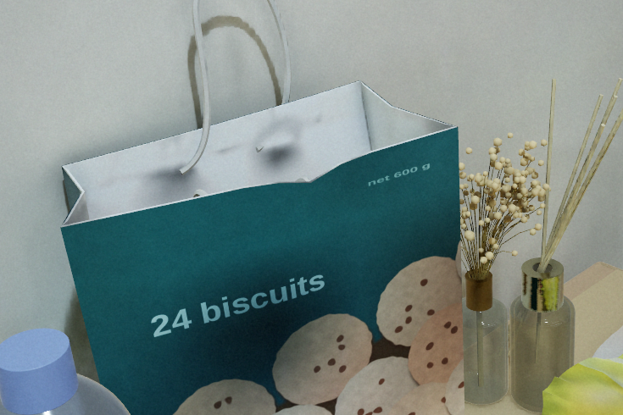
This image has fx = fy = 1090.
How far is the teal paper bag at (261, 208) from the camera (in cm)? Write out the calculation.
Physical size ≈ 22.2 cm
Opposite edges: (68, 213), (460, 204)
Apparent size = √((460 − 68)² + (213 − 204)²) = 392 px
Distance = focal length × physical size ÷ apparent size = 1090 × 22.2 ÷ 392 = 61.7 cm
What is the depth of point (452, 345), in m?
0.68
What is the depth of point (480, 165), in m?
0.89
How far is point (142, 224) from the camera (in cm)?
56.0
